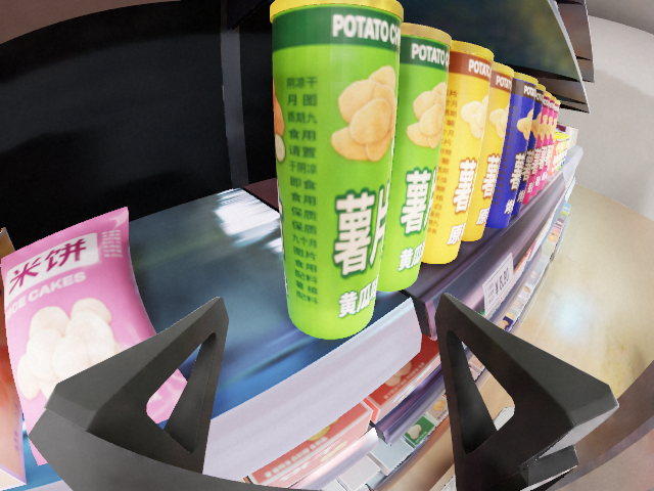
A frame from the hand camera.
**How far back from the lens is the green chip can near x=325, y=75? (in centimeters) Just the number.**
11.2

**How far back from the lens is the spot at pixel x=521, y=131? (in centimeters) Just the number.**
27.8

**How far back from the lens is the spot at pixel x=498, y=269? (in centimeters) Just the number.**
30.9

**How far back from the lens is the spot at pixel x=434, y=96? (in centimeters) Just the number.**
16.4

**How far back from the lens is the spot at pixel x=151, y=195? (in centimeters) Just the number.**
37.7

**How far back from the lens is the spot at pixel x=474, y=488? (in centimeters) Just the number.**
6.0

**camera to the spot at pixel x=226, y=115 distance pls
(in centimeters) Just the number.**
39.6

